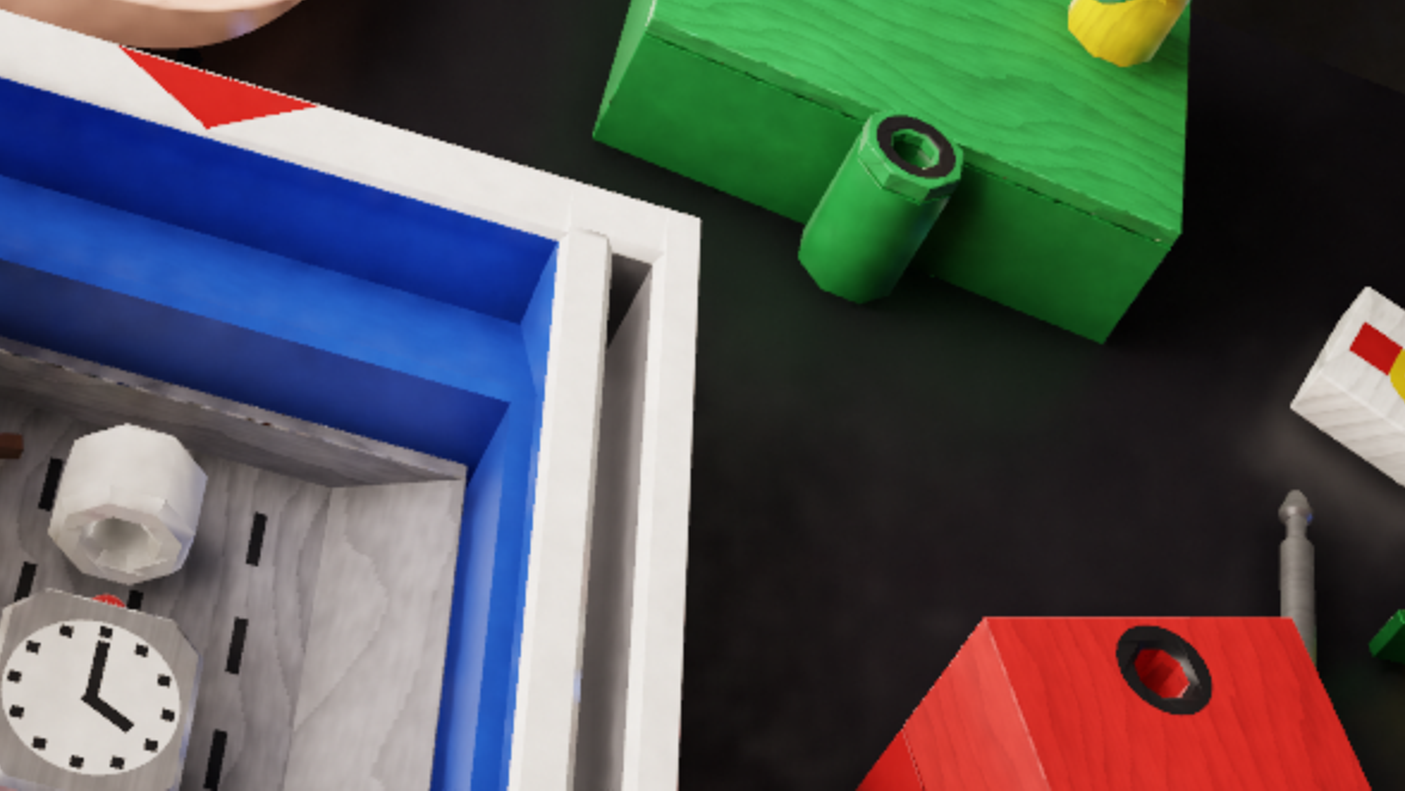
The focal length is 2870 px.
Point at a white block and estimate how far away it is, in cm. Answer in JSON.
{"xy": [1367, 376], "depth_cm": 56.2}
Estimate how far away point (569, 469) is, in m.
0.427
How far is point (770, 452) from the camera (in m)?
0.509
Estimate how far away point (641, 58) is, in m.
0.535
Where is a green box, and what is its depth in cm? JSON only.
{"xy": [1028, 149], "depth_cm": 54.0}
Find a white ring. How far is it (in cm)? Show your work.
Location: (142, 486)
Edge pixels: (108, 580), (149, 430)
Size in the image = sqrt((149 - 108)**2 + (580 - 430)**2) = 156 px
Real size ~ 2.3 cm
Depth = focal length * real size / size in the image = 2870 * 2.3 / 156 = 42.3 cm
